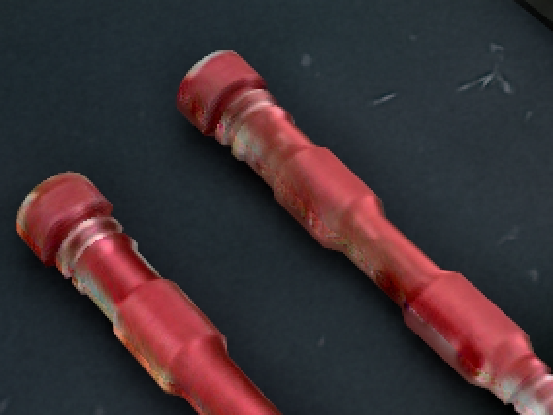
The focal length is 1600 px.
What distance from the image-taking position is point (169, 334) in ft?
0.86

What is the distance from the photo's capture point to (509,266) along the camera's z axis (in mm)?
277

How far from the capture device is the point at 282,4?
321 millimetres

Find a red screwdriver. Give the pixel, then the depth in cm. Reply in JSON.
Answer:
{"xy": [214, 82], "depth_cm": 29.2}

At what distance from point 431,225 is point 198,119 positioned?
0.05 metres

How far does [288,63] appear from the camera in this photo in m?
0.31

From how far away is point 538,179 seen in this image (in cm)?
28.8

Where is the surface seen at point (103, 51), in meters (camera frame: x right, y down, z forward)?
(-0.034, -0.031, 0.318)

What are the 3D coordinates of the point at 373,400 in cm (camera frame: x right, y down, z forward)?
(1.6, 3.2, 26.4)

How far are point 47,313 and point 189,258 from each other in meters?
0.03

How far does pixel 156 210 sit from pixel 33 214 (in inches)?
0.94

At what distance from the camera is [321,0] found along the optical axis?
0.32 metres

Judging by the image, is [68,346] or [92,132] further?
[92,132]

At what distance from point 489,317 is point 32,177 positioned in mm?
93

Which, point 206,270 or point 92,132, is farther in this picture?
point 92,132

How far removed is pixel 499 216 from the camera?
0.28 metres

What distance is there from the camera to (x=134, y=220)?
29.2 cm

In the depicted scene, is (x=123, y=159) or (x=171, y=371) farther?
(x=123, y=159)
